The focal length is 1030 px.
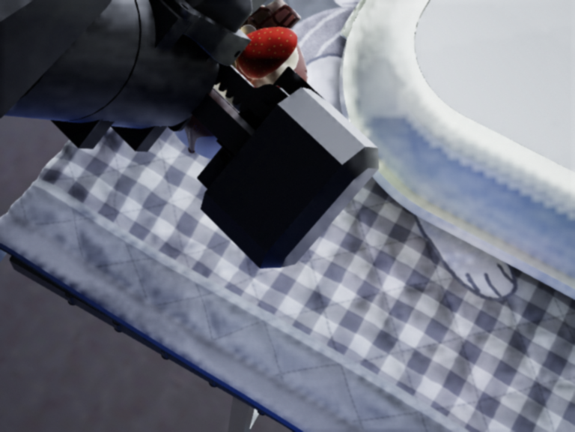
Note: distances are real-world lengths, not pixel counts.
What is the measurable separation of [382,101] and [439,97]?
0.108 feet

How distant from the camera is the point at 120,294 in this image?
21.48 inches

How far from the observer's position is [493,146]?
536 millimetres

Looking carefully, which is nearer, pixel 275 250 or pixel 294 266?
pixel 275 250

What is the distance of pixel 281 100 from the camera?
15.29 inches

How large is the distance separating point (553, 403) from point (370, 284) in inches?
4.51

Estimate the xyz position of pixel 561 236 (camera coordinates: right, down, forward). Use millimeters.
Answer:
(145, 11, 541)

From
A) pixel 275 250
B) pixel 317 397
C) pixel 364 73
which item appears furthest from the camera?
pixel 364 73

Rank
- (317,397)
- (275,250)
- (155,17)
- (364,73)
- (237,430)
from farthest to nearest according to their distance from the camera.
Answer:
(237,430), (364,73), (317,397), (275,250), (155,17)

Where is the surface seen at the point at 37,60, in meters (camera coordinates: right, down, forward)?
(-0.063, -0.039, 0.257)

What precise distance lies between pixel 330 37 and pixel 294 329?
0.183 metres

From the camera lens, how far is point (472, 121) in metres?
0.541

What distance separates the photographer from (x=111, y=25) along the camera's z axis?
0.314 m

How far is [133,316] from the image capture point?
54.1 cm

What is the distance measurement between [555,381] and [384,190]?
0.139 meters

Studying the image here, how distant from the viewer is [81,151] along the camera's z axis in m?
0.573

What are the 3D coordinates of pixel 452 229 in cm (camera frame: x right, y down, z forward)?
(9.1, 0.7, 56.6)

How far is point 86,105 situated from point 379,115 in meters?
0.266

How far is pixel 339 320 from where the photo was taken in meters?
0.550

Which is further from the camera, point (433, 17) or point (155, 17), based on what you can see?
point (433, 17)

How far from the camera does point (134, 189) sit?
0.568 m

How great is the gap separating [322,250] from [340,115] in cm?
18.2
